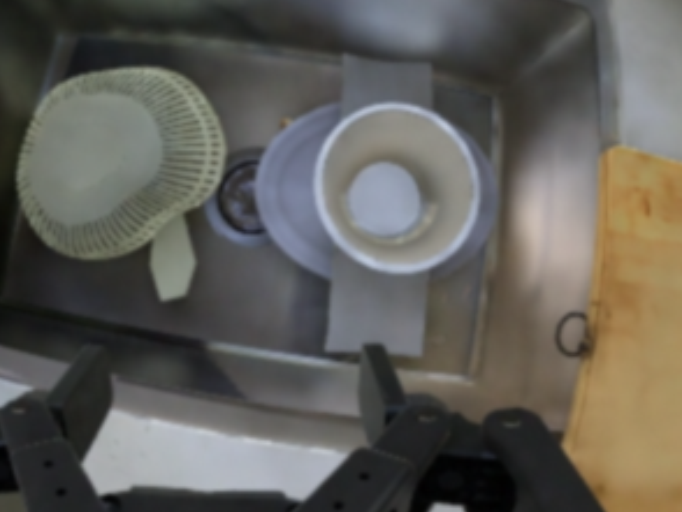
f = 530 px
Where along the depth axis is the cream bowl located at (414,172), counting from the camera? I need it in centimetres. Leave out the unit. Answer: 53.4
checking depth order, the pale yellow colander located at (103,151) or the spot at (35,455) nearer the camera? Answer: spot at (35,455)
Give the range difference of the spot at (437,172) relative to the spot at (618,436). I need it in centimetres. Leave out the unit. Answer: 17.1
